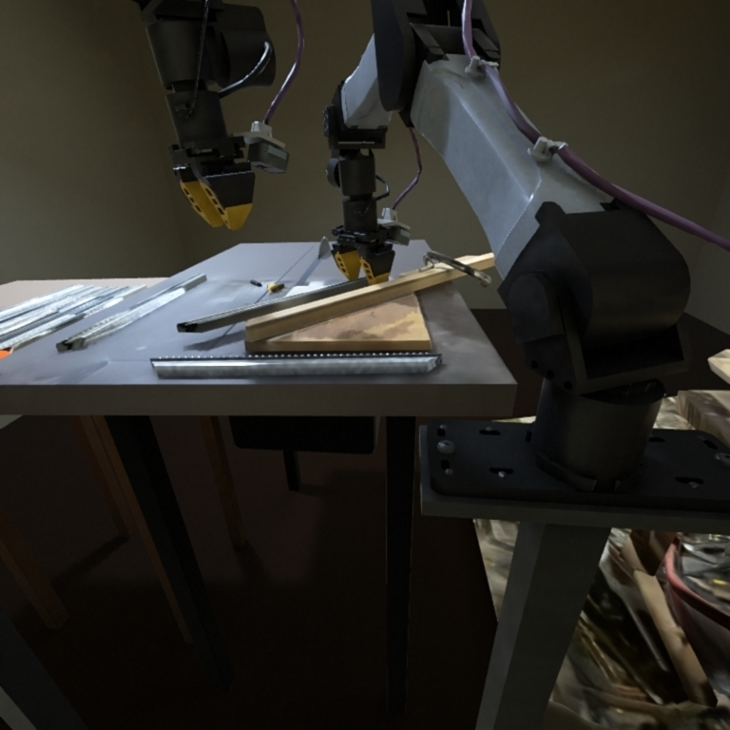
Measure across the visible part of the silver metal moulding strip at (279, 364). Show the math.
True size ≈ 31.9 cm
Edges: (152, 366), (440, 362)
Size in pixels = √((440 - 152)² + (366 - 362)²) = 288 px
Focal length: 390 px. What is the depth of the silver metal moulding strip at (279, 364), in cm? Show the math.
Depth = focal length · true size / size in pixels = 390 · 31.9 / 288 = 43.2 cm
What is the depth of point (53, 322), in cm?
67.8
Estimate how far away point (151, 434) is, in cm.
66.5
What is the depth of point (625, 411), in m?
0.20
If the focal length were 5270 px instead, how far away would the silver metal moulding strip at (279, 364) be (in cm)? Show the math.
Depth = focal length · true size / size in pixels = 5270 · 31.9 / 288 = 583.7 cm
